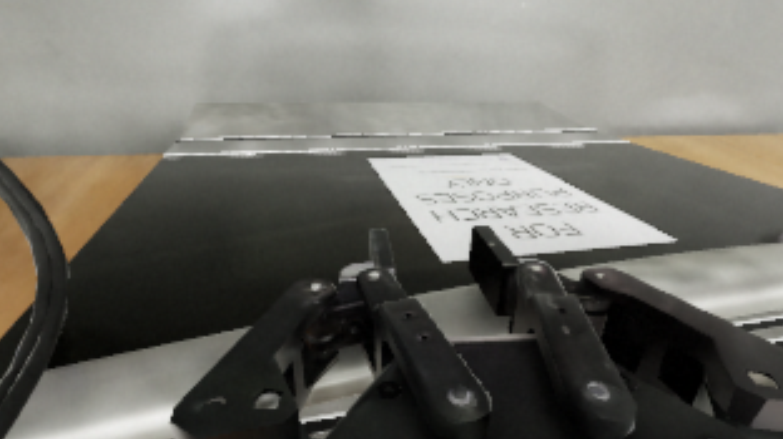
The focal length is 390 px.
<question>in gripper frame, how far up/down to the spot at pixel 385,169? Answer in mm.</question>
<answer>The up/down offset of the spot at pixel 385,169 from the tool axis, in gripper coordinates, is 44 mm down.</answer>
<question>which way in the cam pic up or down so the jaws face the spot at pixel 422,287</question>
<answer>Head down to aim at the spot at pixel 422,287.</answer>
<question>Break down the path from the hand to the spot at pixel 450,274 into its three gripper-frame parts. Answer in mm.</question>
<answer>36 mm right, 62 mm down and 87 mm forward in the gripper frame.</answer>
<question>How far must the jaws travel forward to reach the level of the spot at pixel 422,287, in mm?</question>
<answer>71 mm in the pointing direction.</answer>
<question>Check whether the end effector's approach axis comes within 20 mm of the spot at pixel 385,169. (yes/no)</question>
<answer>no</answer>
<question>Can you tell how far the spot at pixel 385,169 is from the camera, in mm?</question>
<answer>I'd say 493 mm.</answer>
